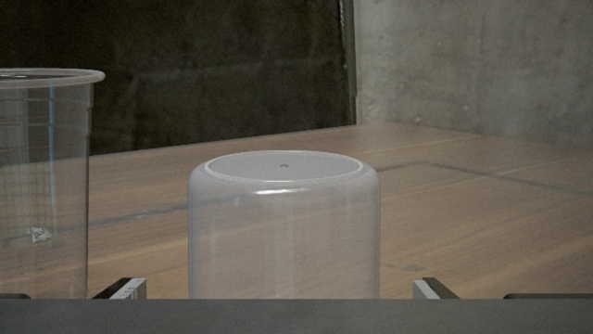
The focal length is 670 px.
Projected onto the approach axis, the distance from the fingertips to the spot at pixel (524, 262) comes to 22.5cm.
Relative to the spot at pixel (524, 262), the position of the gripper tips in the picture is lower.
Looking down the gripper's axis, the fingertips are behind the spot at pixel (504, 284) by 18.7cm.
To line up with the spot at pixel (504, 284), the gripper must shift right.
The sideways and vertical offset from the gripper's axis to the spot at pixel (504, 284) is 12.4cm to the right and 3.7cm down.
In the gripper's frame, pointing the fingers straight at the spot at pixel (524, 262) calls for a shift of 14.9cm to the right and 3.1cm down.
